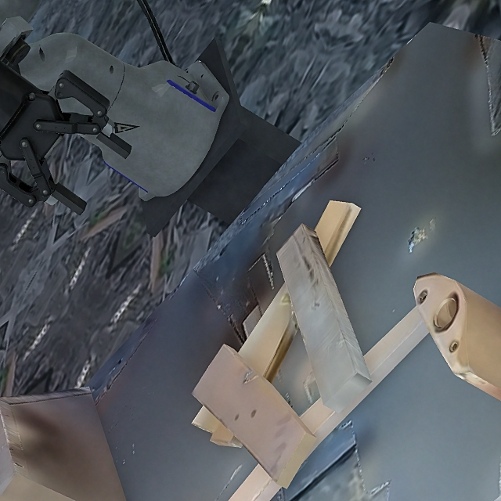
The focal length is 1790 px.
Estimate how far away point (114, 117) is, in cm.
225.5
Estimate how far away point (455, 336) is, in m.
1.524
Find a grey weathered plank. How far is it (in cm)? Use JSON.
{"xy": [326, 315], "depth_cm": 181.9}
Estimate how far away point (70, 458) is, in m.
2.051
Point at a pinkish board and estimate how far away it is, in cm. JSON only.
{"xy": [244, 391], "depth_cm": 189.8}
